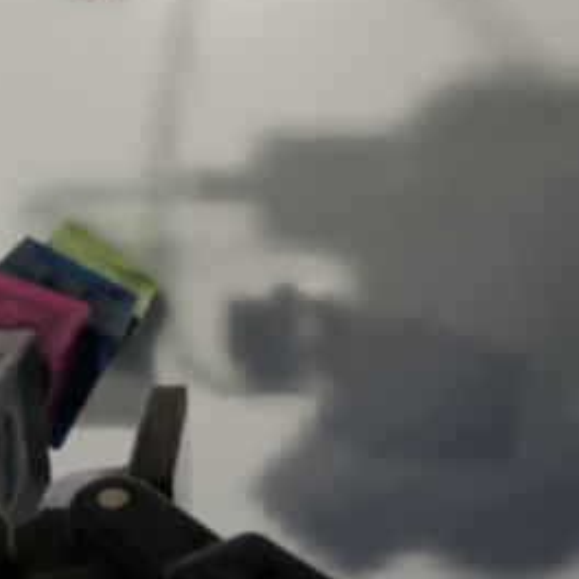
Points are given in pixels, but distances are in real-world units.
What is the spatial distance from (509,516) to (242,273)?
19.7 centimetres

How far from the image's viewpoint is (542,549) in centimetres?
47.6

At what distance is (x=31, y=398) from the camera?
0.858 feet

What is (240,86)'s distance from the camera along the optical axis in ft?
1.301

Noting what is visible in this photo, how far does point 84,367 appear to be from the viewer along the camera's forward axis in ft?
1.064

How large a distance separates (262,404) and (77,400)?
13.8 cm

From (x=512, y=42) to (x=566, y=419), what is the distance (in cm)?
18.9

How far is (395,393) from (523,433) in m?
0.070

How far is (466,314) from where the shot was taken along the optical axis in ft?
1.420

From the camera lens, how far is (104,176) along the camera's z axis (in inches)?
16.04

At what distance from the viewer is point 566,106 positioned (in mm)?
403

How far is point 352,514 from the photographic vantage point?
46.7cm

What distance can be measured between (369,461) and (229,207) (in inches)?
6.06

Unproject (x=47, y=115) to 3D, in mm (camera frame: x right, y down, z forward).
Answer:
(-112, -80, 398)

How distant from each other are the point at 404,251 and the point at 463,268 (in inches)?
1.18

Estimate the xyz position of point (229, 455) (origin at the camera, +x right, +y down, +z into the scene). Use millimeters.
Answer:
(-32, 88, 455)

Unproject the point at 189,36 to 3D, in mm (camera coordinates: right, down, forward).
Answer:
(-45, -112, 389)

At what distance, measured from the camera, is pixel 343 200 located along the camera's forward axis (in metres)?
0.414
